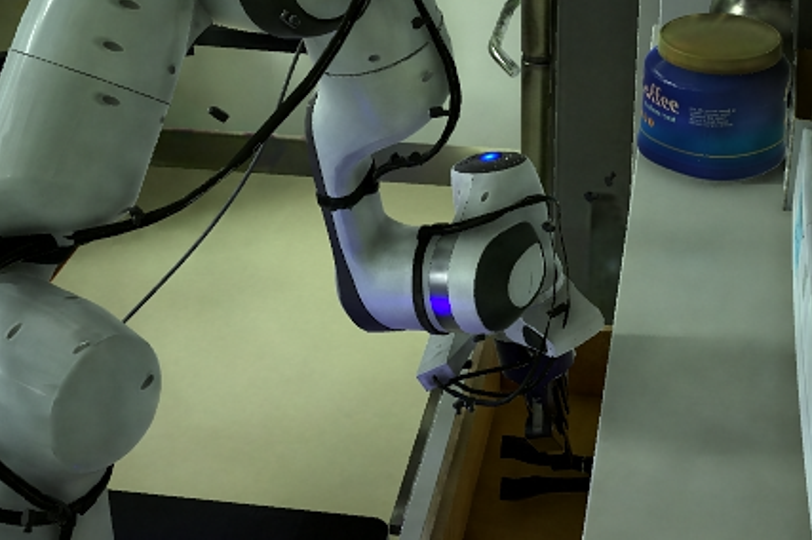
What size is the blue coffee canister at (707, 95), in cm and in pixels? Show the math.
Physical size ≈ 17.2 cm
Opposite edges: (643, 91), (786, 102)
Size in the image = √((786 - 643)² + (102 - 91)²) = 143 px
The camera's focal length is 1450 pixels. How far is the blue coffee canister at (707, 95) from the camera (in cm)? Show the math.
Depth = focal length · physical size / size in the image = 1450 · 17.2 / 143 = 174.4 cm
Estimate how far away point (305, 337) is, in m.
2.941
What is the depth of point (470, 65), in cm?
334.3
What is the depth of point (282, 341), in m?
2.929
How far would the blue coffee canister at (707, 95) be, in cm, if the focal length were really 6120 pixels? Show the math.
Depth = focal length · physical size / size in the image = 6120 · 17.2 / 143 = 736.1 cm
